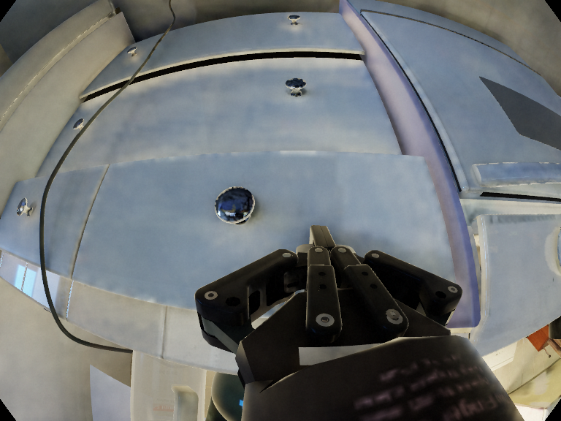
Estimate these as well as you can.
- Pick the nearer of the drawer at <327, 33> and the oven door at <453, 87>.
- Going with the oven door.
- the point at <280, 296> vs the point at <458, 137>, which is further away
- The point at <458, 137> sits farther back.
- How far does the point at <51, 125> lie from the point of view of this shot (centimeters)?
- 35.6 centimeters, roughly.
